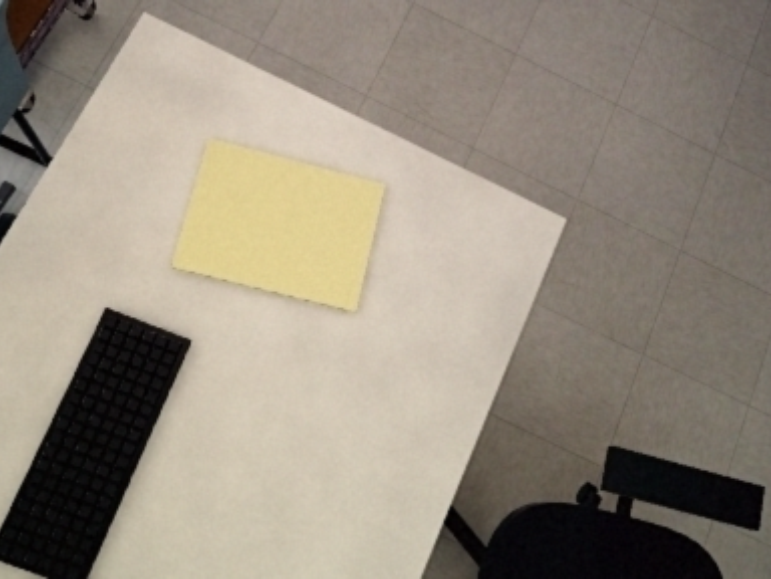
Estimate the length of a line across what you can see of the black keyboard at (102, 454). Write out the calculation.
Physical size: about 13.0 cm
Endpoints: (48, 430), (136, 469)
Size in the image = sqrt((136 - 48)^2 + (469 - 430)^2) = 96 px
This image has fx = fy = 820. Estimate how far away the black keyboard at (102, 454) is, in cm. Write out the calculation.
Depth = focal length * physical size / size in the image = 820 * 13.0 / 96 = 111.0 cm
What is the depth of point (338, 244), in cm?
126.0
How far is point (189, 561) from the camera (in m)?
1.13
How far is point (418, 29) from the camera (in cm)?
218.5
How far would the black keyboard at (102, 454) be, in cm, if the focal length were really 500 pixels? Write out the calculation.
Depth = focal length * physical size / size in the image = 500 * 13.0 / 96 = 67.7 cm
